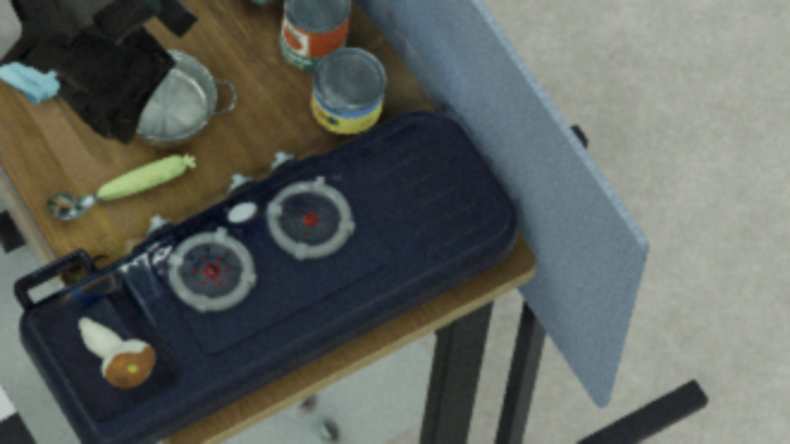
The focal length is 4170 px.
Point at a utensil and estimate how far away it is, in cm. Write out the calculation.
Position in the image: (75, 204)
Edges: (48, 211), (195, 164)
Size in the image = sqrt((195 - 48)**2 + (211 - 164)**2) = 154 px
Physical size ~ 15.0 cm
Distance = focal length * physical size / size in the image = 4170 * 15.0 / 154 = 406.2 cm
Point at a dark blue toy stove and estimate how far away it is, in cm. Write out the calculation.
Position in the image: (230, 278)
Edges: (45, 381), (486, 161)
Size in the image = sqrt((486 - 45)**2 + (381 - 161)**2) = 493 px
Physical size ~ 47.9 cm
Distance = focal length * physical size / size in the image = 4170 * 47.9 / 493 = 405.2 cm
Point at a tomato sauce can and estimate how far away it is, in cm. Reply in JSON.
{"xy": [318, 27], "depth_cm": 404.6}
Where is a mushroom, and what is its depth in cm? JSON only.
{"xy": [106, 344], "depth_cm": 391.4}
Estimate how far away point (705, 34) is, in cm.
491.2
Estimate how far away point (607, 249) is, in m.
3.830
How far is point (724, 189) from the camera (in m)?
4.810
